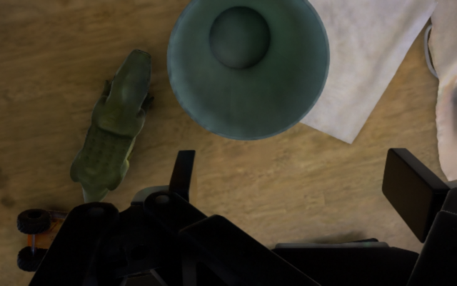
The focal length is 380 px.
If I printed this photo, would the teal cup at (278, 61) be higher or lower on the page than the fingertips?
Higher

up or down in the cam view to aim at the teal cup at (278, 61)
Up

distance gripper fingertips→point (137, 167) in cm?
22.4 centimetres

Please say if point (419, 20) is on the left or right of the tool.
Right

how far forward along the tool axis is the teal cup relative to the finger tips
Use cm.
13.7 centimetres

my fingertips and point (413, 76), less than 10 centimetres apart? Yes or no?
No

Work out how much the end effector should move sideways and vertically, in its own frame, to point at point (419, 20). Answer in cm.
Right 14.3 centimetres, up 4.1 centimetres

